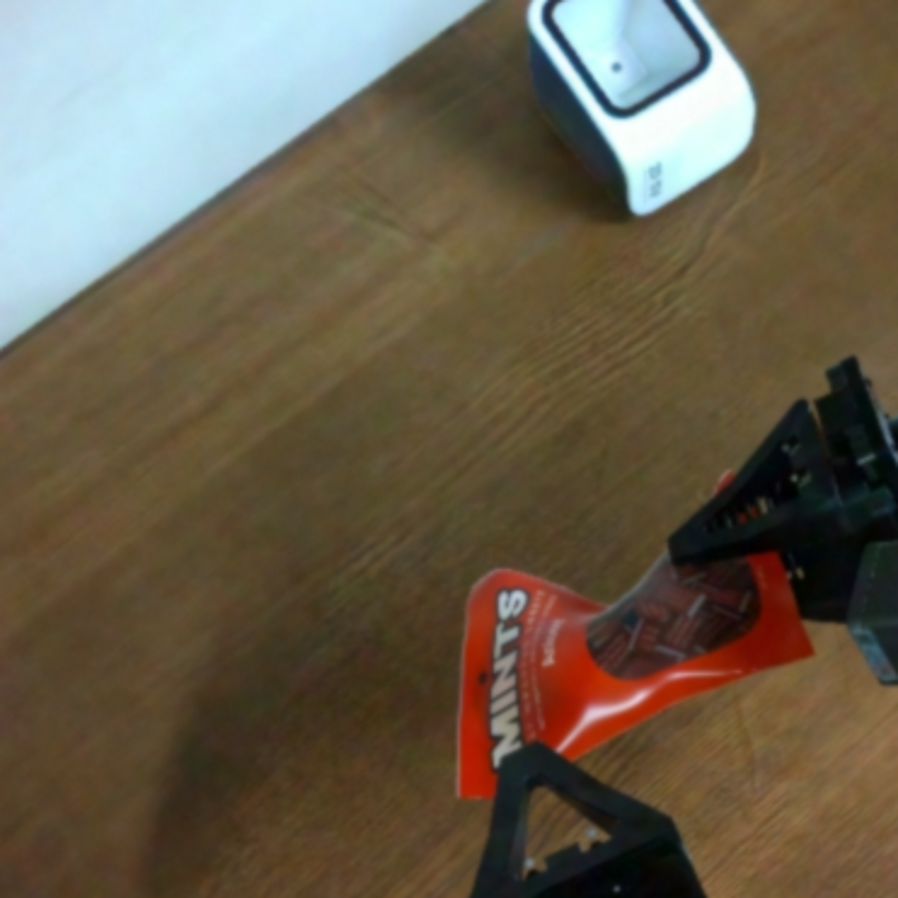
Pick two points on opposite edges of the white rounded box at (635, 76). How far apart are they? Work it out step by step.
True size ≈ 10.5 cm
Endpoints: (557, 131), (708, 26)
Size in the image = √((708 - 557)² + (131 - 26)²) = 184 px
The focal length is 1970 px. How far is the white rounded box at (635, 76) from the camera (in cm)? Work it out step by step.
Distance from the camera = focal length · true size / size in the image = 1970 · 10.5 / 184 = 112.4 cm
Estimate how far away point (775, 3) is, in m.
1.194
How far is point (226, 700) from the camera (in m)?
1.007
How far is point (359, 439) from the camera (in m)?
1.073
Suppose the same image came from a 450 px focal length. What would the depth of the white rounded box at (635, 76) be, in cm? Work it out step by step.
Distance from the camera = focal length · true size / size in the image = 450 · 10.5 / 184 = 25.7 cm
